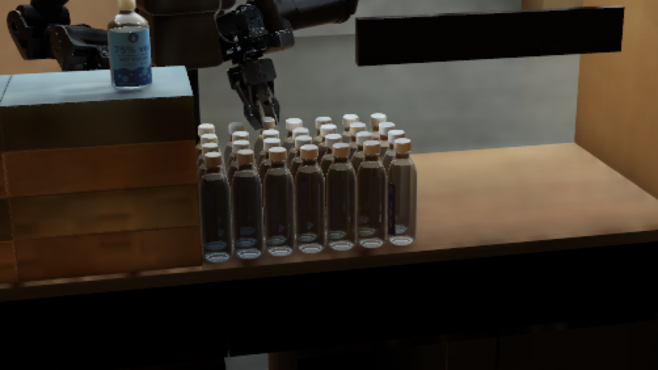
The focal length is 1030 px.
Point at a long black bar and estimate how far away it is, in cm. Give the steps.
Position in the image: (503, 42)
Edge pixels: (355, 42), (622, 27)
Span in the image = √((622 - 355)² + (42 - 27)²) = 267 px
True span ≈ 50.5 cm
Distance from the camera = focal length · true span / span in the image = 1030 · 50.5 / 267 = 194.8 cm
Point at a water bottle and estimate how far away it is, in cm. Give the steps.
Position in the image: (341, 206)
Edge pixels: (341, 143), (341, 250)
Span in the image = 250 - 143 = 107 px
True span ≈ 20.6 cm
Distance from the camera = focal length · true span / span in the image = 1030 · 20.6 / 107 = 198.3 cm
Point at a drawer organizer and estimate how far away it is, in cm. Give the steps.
Position in the image: (97, 186)
Edge pixels: (94, 71), (105, 273)
Span in the image = √((105 - 94)² + (273 - 71)²) = 202 px
True span ≈ 38.2 cm
Distance from the camera = focal length · true span / span in the image = 1030 · 38.2 / 202 = 194.8 cm
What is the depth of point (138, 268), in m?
1.870
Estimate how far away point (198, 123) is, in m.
2.711
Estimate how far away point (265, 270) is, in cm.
190.1
